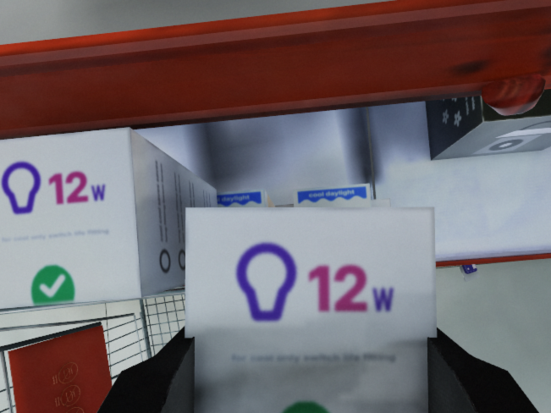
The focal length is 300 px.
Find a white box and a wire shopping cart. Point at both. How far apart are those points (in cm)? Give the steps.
White box: pixel (346, 357), depth ≈ 7.8 cm
Wire shopping cart: pixel (67, 382), depth ≈ 54.9 cm
Offset in the image plane ≈ 47.4 cm
Depth offset = 54.9 - 7.8 = 47.1 cm
Distance = √(offset in the image plane² + depth offset²) = √(47.4² + 47.1²) = 66.8 cm
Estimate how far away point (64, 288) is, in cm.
11.5
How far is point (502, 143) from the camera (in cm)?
38.6
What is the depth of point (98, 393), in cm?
59.6
